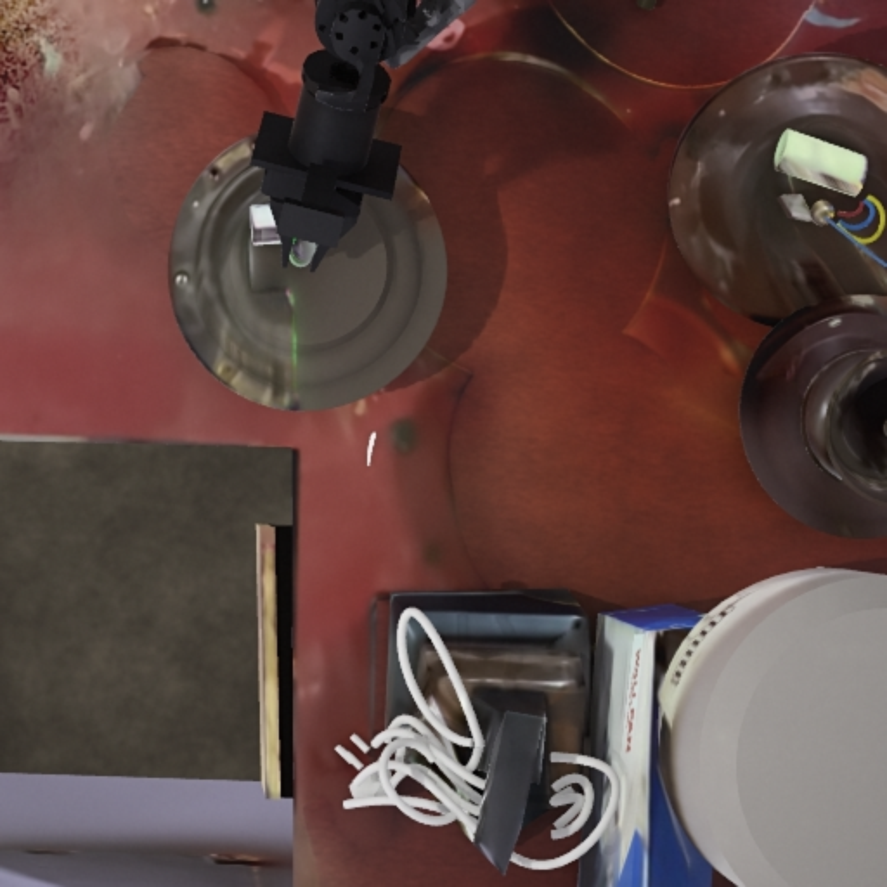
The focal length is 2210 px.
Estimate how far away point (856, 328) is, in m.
1.745
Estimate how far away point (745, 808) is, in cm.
144.4
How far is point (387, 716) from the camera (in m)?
1.737
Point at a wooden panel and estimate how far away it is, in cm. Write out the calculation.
Position in the image: (272, 725)
Opposite edges: (265, 525), (270, 798)
Span in the image = √((270 − 265)² + (798 − 525)²) = 273 px
Physical span ≈ 22.8 cm
Depth = focal length × physical span ÷ span in the image = 2210 × 22.8 ÷ 273 = 184.6 cm
